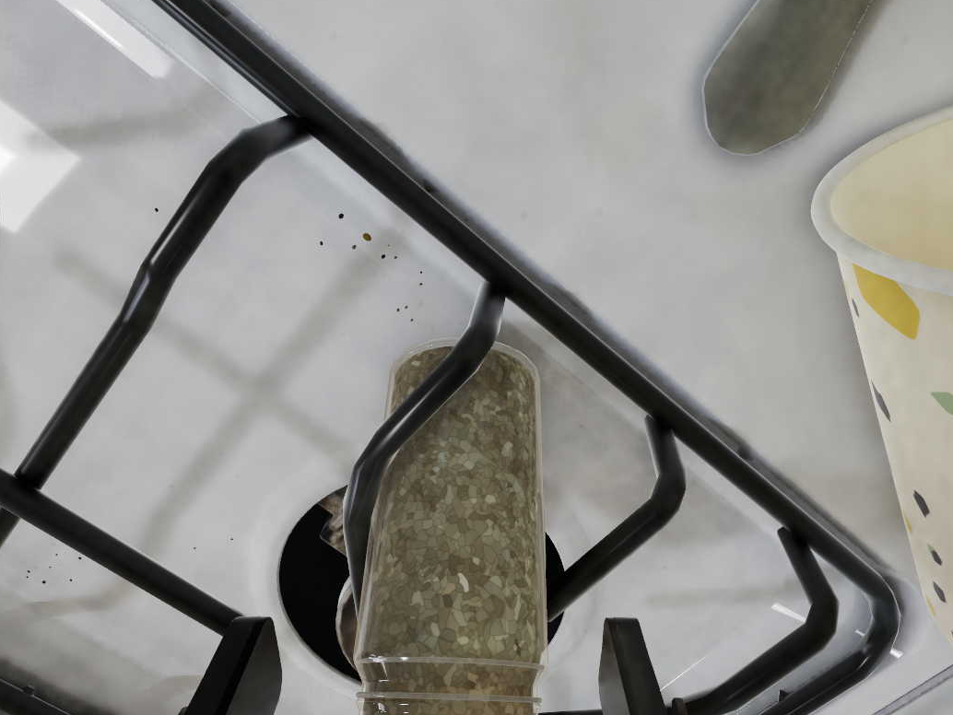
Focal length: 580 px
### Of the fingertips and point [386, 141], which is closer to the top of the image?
Point [386, 141] is nearer the top of the image than the fingertips.

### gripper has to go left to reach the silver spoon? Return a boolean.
False

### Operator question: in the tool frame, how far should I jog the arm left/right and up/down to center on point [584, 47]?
Move 3.1 centimetres right and 11.7 centimetres up.

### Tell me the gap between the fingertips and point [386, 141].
The fingertips are 10.8 centimetres from point [386, 141].

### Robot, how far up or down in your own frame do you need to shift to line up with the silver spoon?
Should be 11.8 centimetres up.

